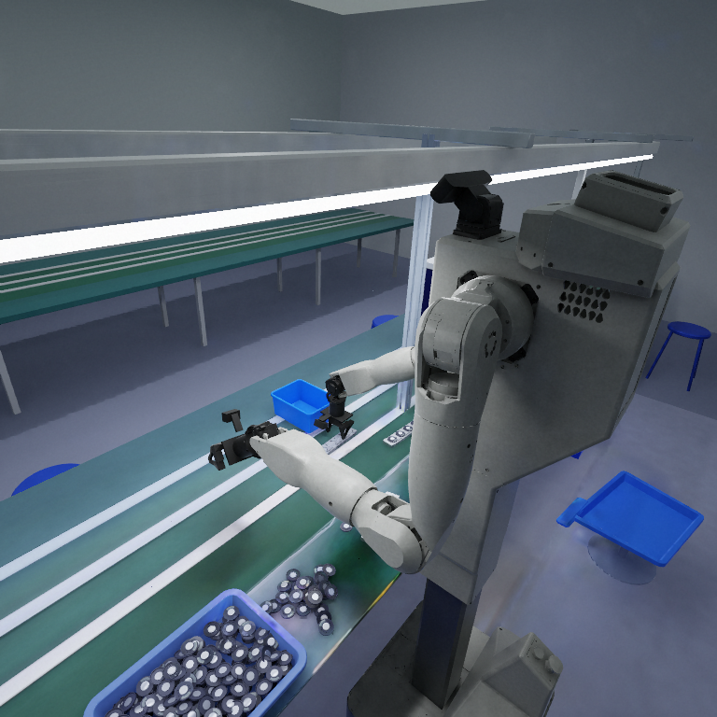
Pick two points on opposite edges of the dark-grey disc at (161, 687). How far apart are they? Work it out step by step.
Physical span ~ 6.3 cm
Edges: (150, 674), (169, 695)
Span in pixels = sqrt((169 - 150)**2 + (695 - 674)**2) = 28 px
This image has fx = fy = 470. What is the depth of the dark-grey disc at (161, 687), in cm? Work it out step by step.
Distance = focal length * physical span / span in pixels = 470 * 6.3 / 28 = 105.8 cm
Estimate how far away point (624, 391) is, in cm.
77.3
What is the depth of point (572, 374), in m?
0.81
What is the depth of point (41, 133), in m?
1.06
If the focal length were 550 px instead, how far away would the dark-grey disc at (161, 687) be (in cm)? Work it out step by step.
Distance = focal length * physical span / span in pixels = 550 * 6.3 / 28 = 123.8 cm
